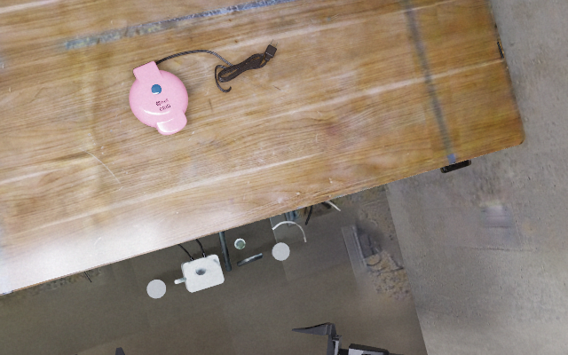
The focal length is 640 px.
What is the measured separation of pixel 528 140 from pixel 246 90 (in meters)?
0.737

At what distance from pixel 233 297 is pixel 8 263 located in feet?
3.562

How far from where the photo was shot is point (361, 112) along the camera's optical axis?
4.946ft

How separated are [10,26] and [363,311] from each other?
160.7cm

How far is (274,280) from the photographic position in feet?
7.583

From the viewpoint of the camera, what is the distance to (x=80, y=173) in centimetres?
133.1

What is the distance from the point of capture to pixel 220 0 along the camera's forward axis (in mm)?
1437

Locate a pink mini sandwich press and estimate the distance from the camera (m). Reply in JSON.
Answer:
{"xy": [161, 105], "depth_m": 1.312}

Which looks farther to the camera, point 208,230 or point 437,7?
point 437,7

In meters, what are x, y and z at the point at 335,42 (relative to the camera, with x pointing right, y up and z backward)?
(0.123, 0.320, -1.503)

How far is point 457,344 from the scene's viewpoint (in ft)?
7.258

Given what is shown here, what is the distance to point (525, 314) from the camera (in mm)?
1803

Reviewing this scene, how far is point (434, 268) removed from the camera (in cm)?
223.5

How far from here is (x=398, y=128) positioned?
5.020ft

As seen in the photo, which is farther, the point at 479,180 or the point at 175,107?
the point at 479,180

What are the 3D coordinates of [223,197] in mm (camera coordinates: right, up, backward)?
(-135, -44, -1407)

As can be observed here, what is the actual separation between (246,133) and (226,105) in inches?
3.03

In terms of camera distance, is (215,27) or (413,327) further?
(413,327)
